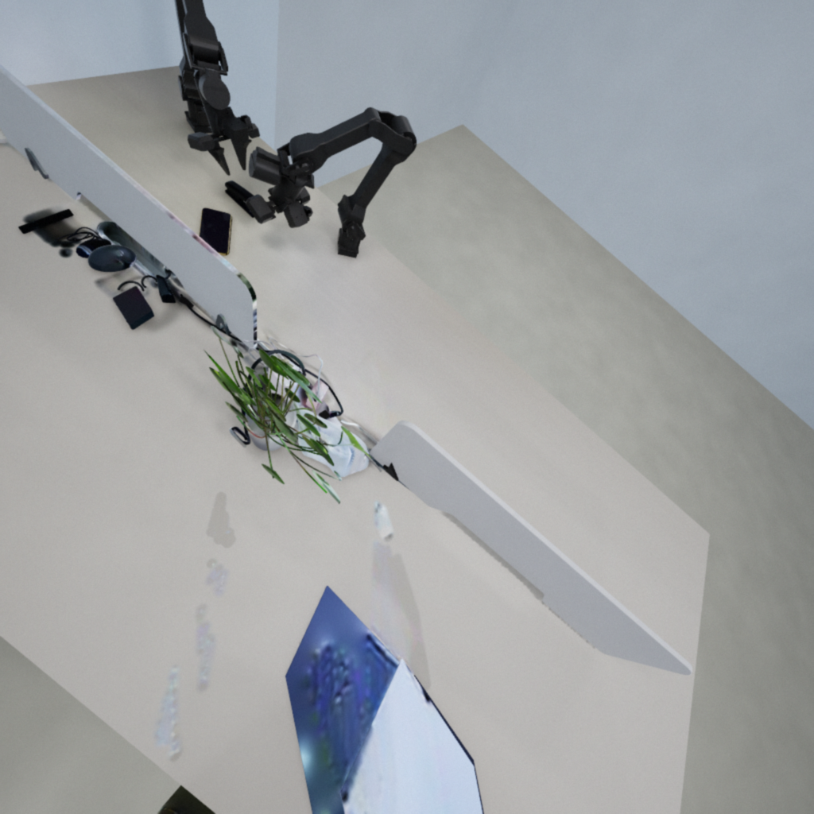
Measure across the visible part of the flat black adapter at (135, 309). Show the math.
Physical size ≈ 8.5 cm
Endpoints: (124, 291), (143, 322)
Apparent size = √((143 - 124)² + (322 - 291)²) = 36 px
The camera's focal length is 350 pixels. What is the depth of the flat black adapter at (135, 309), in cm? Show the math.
Depth = focal length × physical size / apparent size = 350 × 8.5 / 36 = 82.6 cm
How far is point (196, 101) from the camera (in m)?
1.06
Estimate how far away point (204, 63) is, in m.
0.80
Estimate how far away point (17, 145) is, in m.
0.86
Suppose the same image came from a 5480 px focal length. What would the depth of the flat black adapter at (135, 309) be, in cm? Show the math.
Depth = focal length × physical size / apparent size = 5480 × 8.5 / 36 = 1293.9 cm
